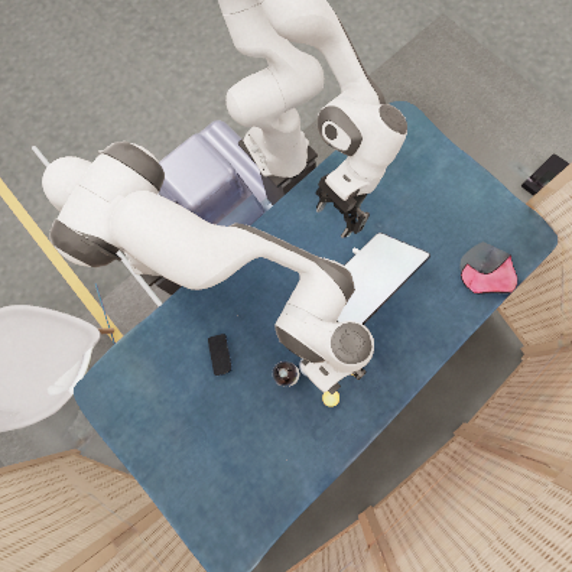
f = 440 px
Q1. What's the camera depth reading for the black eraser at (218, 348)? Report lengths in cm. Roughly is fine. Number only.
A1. 128

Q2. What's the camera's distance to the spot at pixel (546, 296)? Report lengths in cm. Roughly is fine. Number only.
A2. 154

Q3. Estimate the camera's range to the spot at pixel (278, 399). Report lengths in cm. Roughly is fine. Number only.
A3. 126

